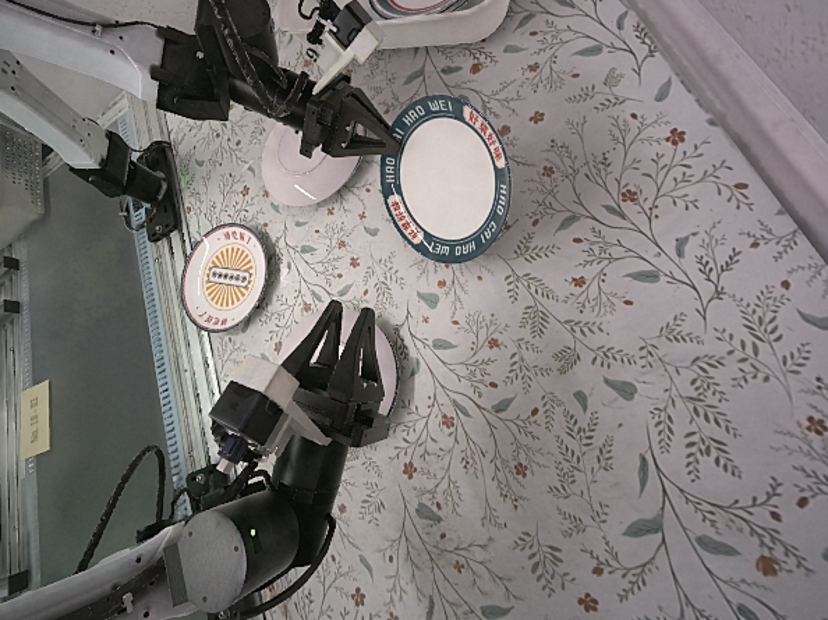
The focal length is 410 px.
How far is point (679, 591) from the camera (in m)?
0.368
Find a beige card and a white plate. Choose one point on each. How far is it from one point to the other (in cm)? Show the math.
Beige card: at (31, 411), depth ≈ 81.8 cm
White plate: at (443, 218), depth ≈ 47.1 cm
Offset in the image plane ≈ 82.5 cm
Depth offset = 81.8 - 47.1 = 34.7 cm
Distance = sqrt(offset in the image plane^2 + depth offset^2) = sqrt(82.5^2 + 34.7^2) = 89.5 cm
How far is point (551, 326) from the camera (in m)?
0.452
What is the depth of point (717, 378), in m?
0.384
